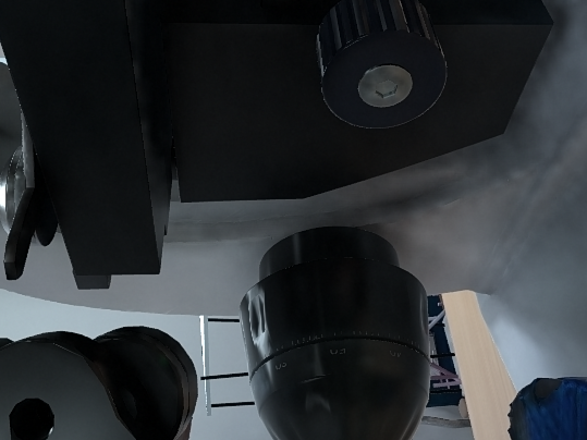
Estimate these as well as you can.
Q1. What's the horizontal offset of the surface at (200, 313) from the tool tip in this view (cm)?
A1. 5.3 left

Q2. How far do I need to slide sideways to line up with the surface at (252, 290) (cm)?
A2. 2.8 left

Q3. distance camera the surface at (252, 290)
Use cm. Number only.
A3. 17.1

